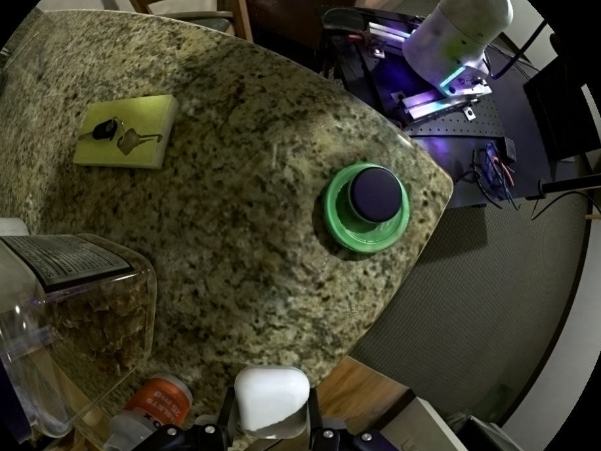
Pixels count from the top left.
In the gripper's forward direction, the gap from the tips to the keys at (109, 129) measures 34 millimetres.
Along the gripper's own axes, the yellow sponge at (144, 109) is offset from the fingertips by 119 millimetres left, 219 millimetres up and 41 millimetres forward.
In the gripper's camera frame, the direction toward the keys at (109, 129) is up.
